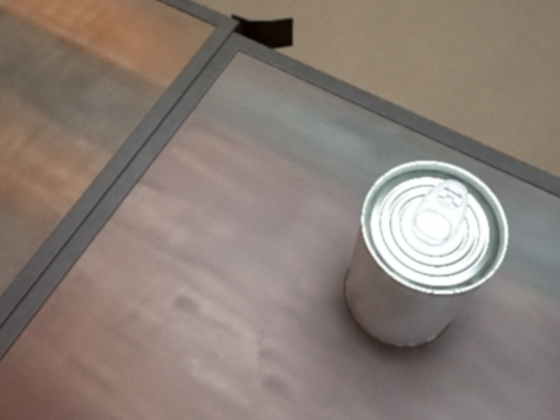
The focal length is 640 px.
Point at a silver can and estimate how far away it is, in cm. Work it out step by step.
Location: (418, 238)
Edges: (362, 205), (470, 298)
Apparent size = sqrt((470 - 362)^2 + (298 - 205)^2) = 143 px
Physical size: about 5.2 cm
Distance = focal length * physical size / apparent size = 640 * 5.2 / 143 = 23.3 cm
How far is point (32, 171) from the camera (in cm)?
36.2
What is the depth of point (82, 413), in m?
0.30
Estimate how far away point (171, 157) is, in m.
0.36
